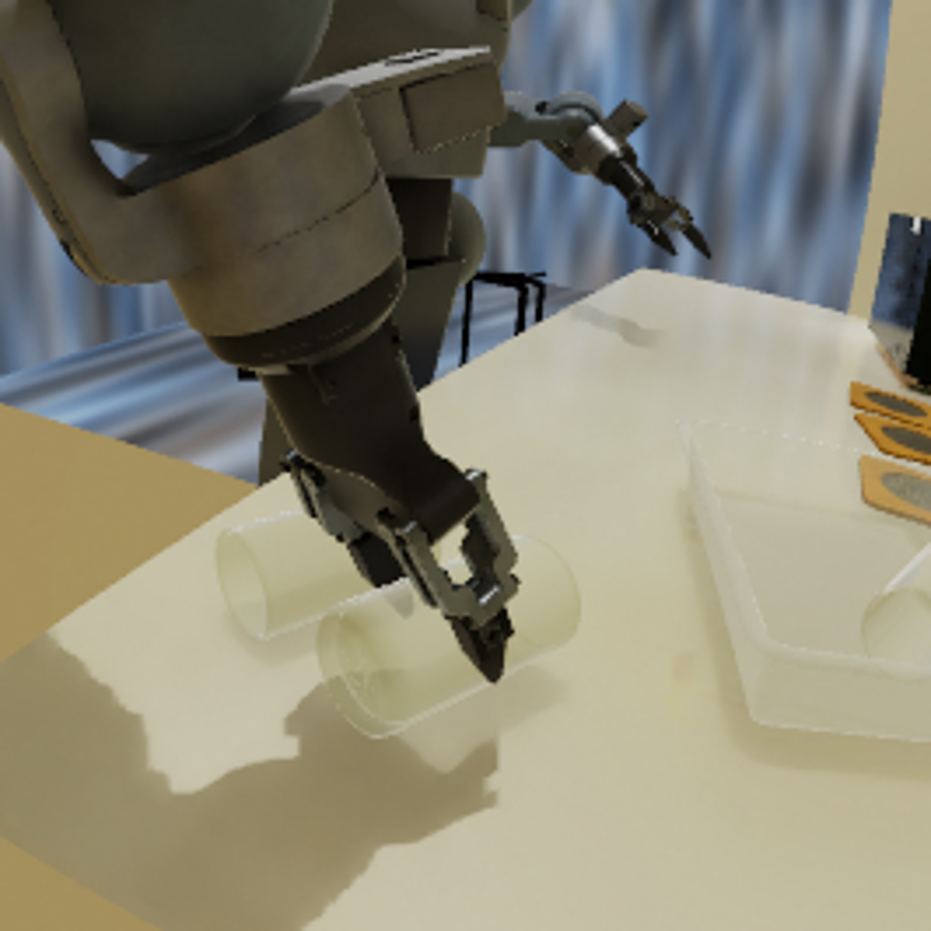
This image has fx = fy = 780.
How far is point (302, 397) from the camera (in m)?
0.244
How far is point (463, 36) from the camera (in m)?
0.647
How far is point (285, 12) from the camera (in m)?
0.151
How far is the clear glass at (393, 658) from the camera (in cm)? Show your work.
Physical span ≈ 5.9 cm
Edge pixels: (362, 595), (423, 717)
Apparent span = √((423 - 362)² + (717 - 595)²) = 136 px
Depth = focal length · physical span / apparent span = 780 · 5.9 / 136 = 33.8 cm
